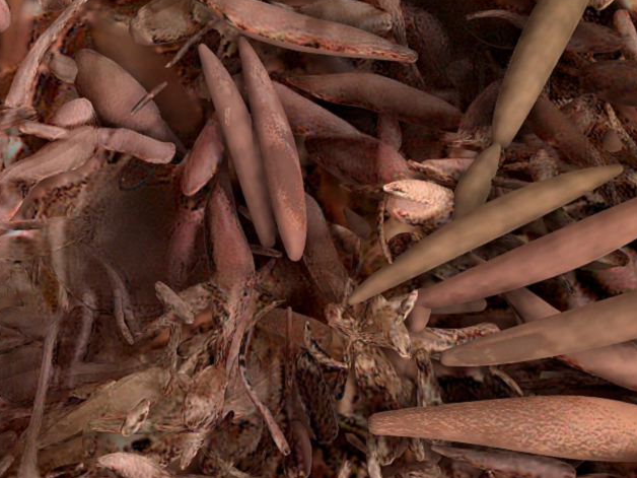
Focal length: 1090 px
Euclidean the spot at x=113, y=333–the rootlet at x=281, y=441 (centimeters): 12.4
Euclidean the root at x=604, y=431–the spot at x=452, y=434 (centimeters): 5.4
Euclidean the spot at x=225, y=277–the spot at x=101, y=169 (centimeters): 9.9
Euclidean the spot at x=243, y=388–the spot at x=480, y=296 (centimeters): 10.8
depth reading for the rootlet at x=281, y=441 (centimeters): 41.5
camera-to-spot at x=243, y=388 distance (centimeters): 45.2
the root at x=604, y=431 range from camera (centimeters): 38.7
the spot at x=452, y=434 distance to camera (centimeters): 39.9
